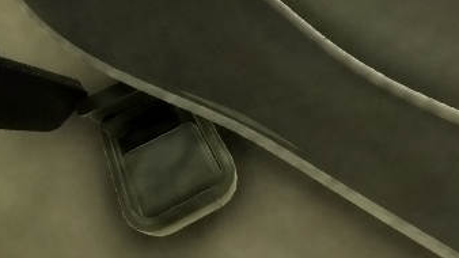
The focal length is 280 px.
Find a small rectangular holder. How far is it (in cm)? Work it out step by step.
Pixel: (167, 145)
Endpoints: (111, 173), (212, 126)
Apparent size = √((212 − 111)² + (173 − 126)²) = 111 px
Real size ≈ 3.8 cm
Depth = focal length × real size / apparent size = 280 × 3.8 / 111 = 9.6 cm
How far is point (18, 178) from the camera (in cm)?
11.5
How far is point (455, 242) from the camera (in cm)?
6.7
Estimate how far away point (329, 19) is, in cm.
7.9
